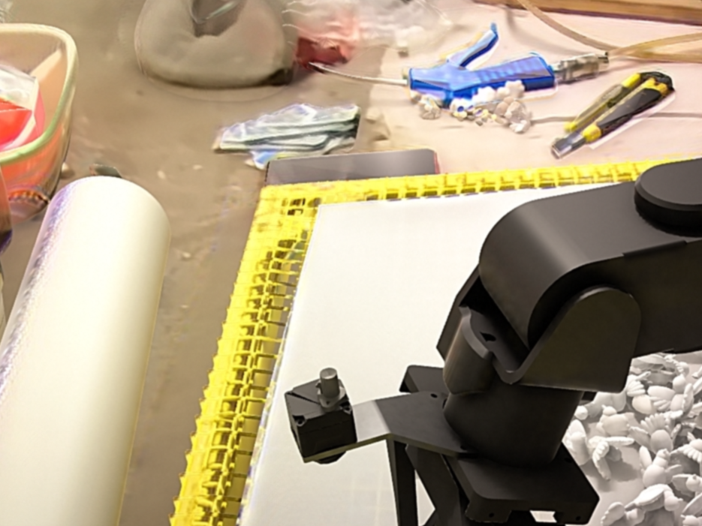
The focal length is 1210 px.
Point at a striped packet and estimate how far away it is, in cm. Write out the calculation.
Position in the image: (287, 131)
Edge pixels: (221, 149), (359, 120)
Size in pixels = √((359 - 221)² + (149 - 120)²) = 141 px
Real size ≈ 13.8 cm
Distance from the camera = focal length · real size / size in pixels = 1210 · 13.8 / 141 = 118.4 cm
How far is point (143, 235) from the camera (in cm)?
91.0
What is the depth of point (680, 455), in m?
0.715
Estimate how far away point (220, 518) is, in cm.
70.4
